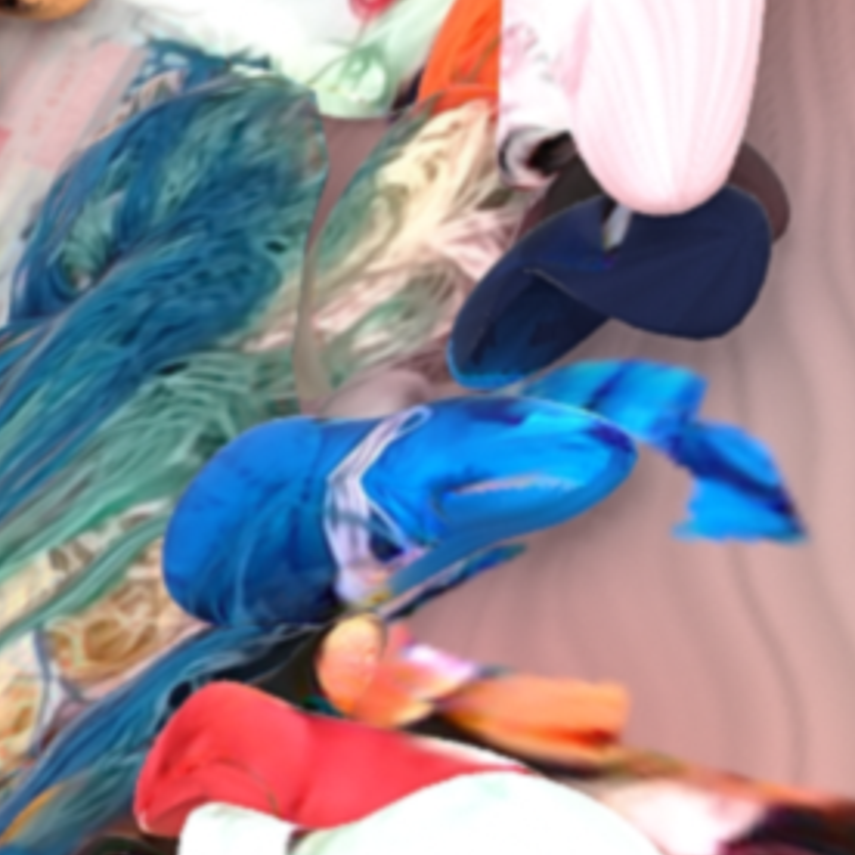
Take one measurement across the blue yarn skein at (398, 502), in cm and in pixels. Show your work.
Actual span ≈ 5.5 cm
Endpoints: (387, 415), (409, 587)
Span in pixels = sqrt((409 - 387)^2 + (587 - 415)^2) = 173 px
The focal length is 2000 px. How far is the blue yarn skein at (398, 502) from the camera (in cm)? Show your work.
Depth = focal length * actual span / span in pixels = 2000 * 5.5 / 173 = 63.6 cm
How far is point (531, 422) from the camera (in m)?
0.608
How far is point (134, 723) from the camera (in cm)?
61.7
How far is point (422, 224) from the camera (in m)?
0.789
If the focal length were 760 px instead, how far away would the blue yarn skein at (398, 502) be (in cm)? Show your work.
Depth = focal length * actual span / span in pixels = 760 * 5.5 / 173 = 24.2 cm
